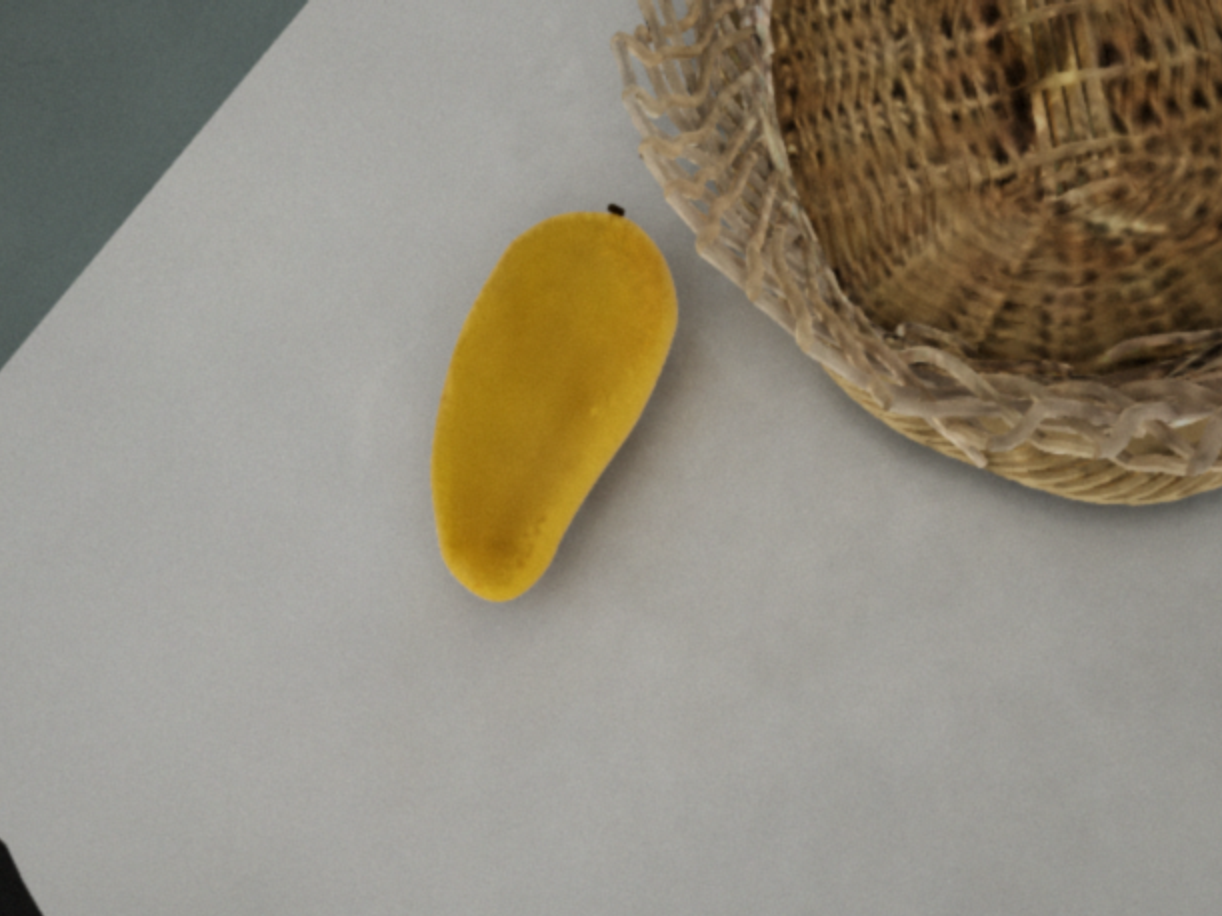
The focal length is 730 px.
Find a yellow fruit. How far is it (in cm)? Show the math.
Location: (577, 365)
Edges: (450, 571), (627, 218)
Span in pixels = √((627 - 450)² + (571 - 218)²) = 395 px
Physical span ≈ 12.1 cm
Depth = focal length · physical span / span in pixels = 730 · 12.1 / 395 = 22.4 cm
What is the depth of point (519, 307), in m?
0.215
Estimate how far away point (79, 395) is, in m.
0.353
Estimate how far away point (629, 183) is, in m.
0.277
